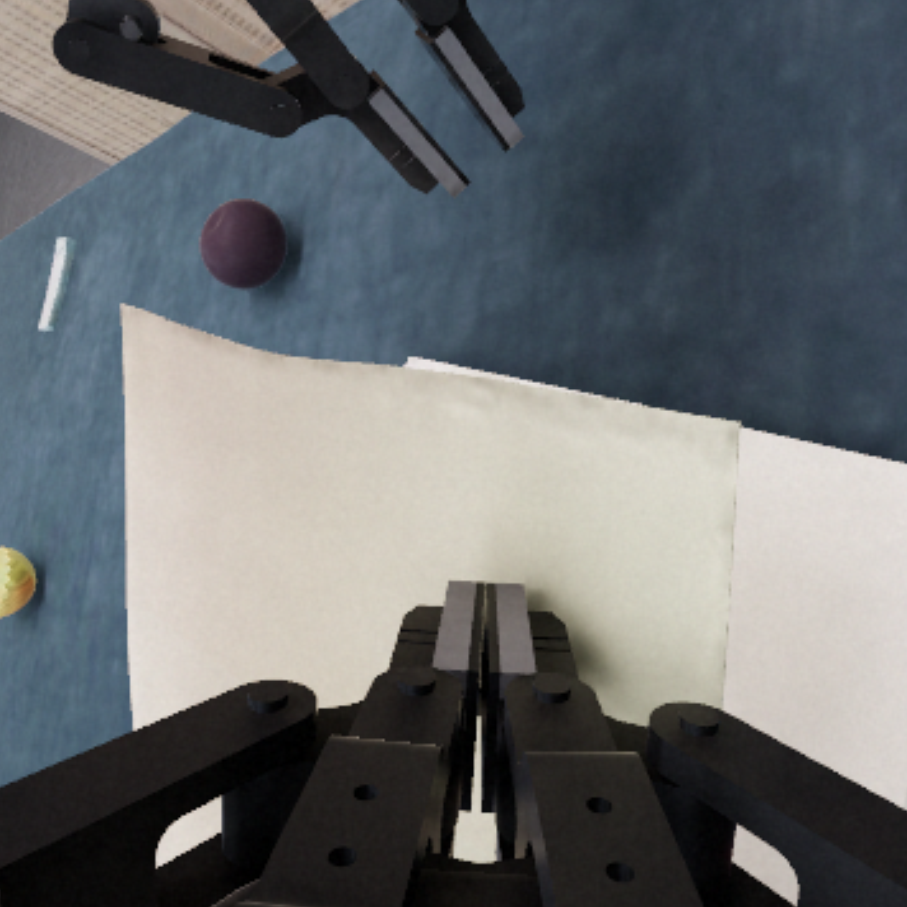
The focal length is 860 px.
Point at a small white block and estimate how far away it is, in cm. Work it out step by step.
Pixel: (67, 258)
Edge pixels: (47, 331), (67, 236)
Apparent span = sqrt((67 - 47)**2 + (331 - 236)**2) = 97 px
Physical span ~ 7.7 cm
Depth = focal length * physical span / apparent span = 860 * 7.7 / 97 = 68.3 cm
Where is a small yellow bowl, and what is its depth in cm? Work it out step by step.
Pixel: (19, 582)
Edge pixels: (1, 616), (16, 550)
Apparent span = sqrt((16 - 1)**2 + (616 - 550)**2) = 68 px
Physical span ~ 4.2 cm
Depth = focal length * physical span / apparent span = 860 * 4.2 / 68 = 53.1 cm
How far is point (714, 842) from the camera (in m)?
0.103
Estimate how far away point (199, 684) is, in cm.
26.1
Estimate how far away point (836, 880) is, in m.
0.085
